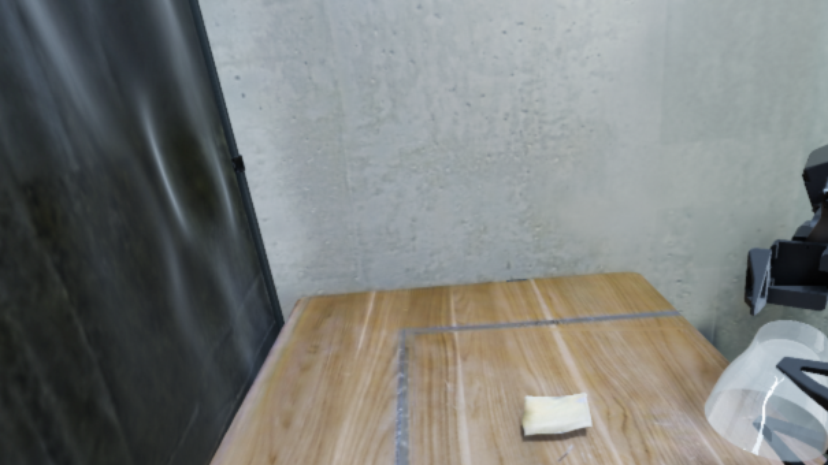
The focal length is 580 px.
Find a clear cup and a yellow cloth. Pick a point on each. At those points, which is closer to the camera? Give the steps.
Clear cup: pixel (767, 410), depth: about 54.2 cm
Yellow cloth: pixel (575, 412), depth: about 74.2 cm
Compare the depths: 54.2 < 74.2
Answer: clear cup
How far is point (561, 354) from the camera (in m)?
0.926
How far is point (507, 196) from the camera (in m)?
1.194
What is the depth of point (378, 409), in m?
0.847
